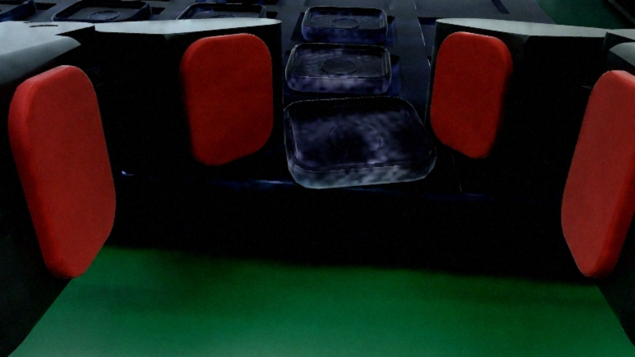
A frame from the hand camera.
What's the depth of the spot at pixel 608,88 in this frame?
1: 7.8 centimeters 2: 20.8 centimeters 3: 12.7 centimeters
1: 7.8 centimeters
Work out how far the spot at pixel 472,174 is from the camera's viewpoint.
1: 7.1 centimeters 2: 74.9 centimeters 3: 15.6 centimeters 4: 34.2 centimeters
3: 15.6 centimeters
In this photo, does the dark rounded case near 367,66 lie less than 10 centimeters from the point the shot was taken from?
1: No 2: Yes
1: No
